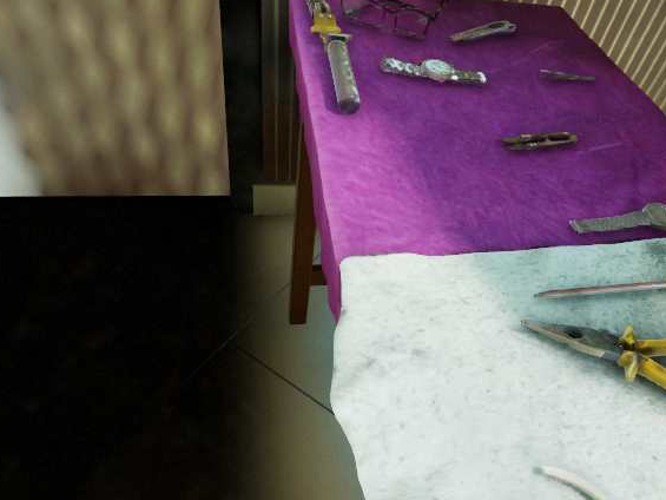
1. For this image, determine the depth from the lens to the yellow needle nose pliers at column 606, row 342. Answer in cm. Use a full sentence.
The yellow needle nose pliers at column 606, row 342 appear at a camera distance of 36 centimeters.
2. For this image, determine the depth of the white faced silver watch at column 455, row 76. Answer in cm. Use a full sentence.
The white faced silver watch at column 455, row 76 appears at a camera distance of 61 centimeters.
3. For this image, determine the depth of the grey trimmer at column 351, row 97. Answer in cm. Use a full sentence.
The grey trimmer at column 351, row 97 appears at a camera distance of 53 centimeters.
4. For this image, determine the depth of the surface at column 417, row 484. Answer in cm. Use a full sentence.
The surface at column 417, row 484 appears at a camera distance of 29 centimeters.
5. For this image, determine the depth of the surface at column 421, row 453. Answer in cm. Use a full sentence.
The surface at column 421, row 453 appears at a camera distance of 31 centimeters.
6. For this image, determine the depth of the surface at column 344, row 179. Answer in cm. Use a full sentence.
The surface at column 344, row 179 appears at a camera distance of 47 centimeters.
